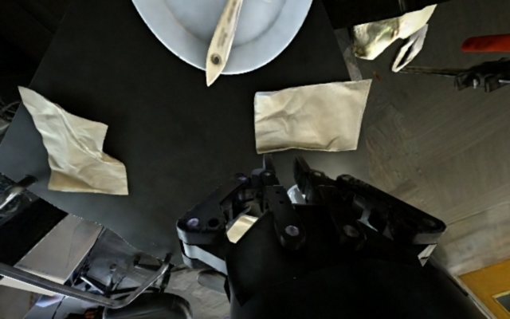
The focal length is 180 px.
What's the approach-axis offset to the paint brush from the fingertips? Give it in cm.
6.4 centimeters
What's the approach-axis offset to the tan napkin located at 299,109 from the fingertips? Give it in cm.
10.2 centimeters
What's the approach-axis offset to the crumpled napkin located at 100,173 from the fingertips? Give it in cm.
9.8 centimeters
What's the approach-axis offset to the point at 44,195 from the fingertips? Give it in cm.
10.2 centimeters
What's the approach-axis offset to the point at 232,113 from the fingertips? Give it in cm.
10.1 centimeters
